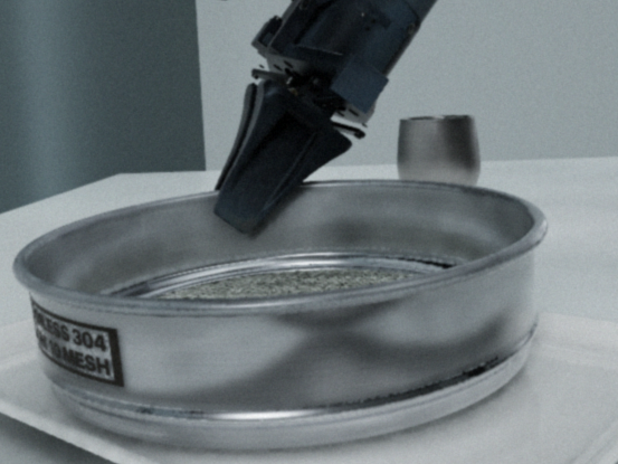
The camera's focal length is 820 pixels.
camera depth of the silver metal sieve at (101,265) (cm): 38
camera depth of the spot at pixel (374,418) (cm): 25
camera depth of the spot at pixel (323,21) (cm): 41
camera depth of the spot at pixel (317,310) (cm): 23
camera depth of the spot at pixel (28,163) (cm): 188
